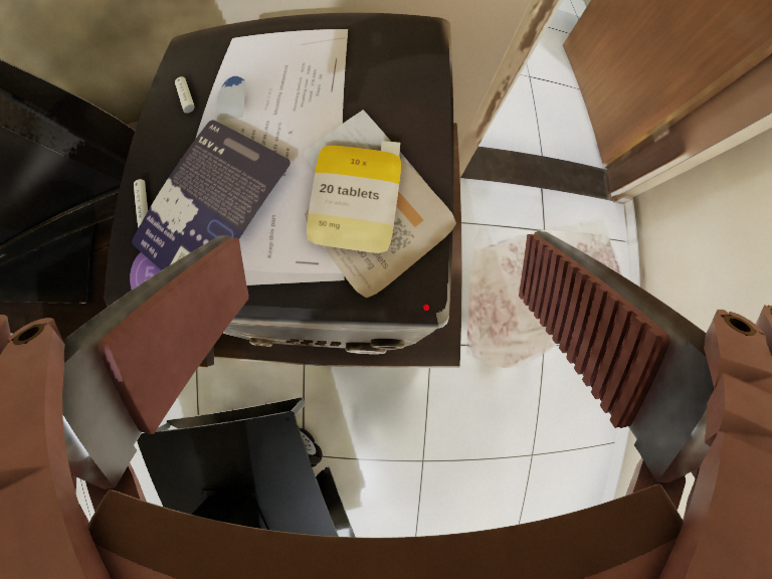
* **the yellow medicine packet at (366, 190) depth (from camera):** 21.6 cm
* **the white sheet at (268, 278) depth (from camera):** 22.1 cm
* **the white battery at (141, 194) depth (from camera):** 21.8 cm
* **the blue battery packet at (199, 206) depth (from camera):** 21.2 cm
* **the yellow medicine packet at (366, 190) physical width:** 5.7 cm
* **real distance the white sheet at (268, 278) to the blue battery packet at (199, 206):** 7.5 cm
